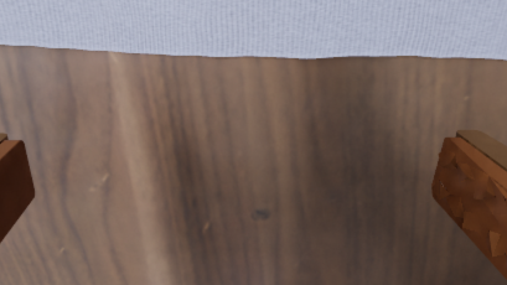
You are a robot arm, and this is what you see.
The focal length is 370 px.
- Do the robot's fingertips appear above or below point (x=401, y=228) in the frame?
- Above.
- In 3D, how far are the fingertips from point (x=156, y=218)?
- 4.6 inches.
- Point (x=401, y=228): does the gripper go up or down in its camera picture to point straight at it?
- Down.
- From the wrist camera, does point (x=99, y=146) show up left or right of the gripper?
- Left.
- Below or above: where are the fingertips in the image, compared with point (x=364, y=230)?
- Above.
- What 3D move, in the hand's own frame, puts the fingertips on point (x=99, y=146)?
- Left by 2.1 inches / down by 1.7 inches / forward by 3.3 inches.
